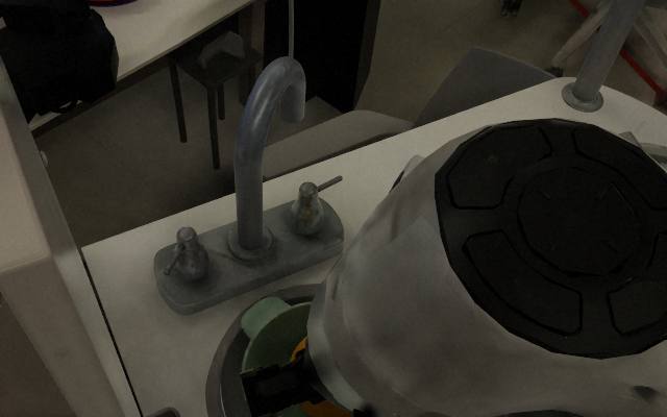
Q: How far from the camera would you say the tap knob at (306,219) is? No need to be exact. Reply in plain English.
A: Approximately 54cm.
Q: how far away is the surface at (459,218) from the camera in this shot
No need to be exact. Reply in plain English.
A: It's roughly 17cm from the lens.
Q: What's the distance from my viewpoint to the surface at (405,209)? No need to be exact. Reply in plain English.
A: It's about 19cm away.
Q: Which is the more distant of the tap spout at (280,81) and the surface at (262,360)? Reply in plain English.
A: the surface at (262,360)
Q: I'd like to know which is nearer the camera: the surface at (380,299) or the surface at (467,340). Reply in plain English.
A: The nearer one is the surface at (467,340).
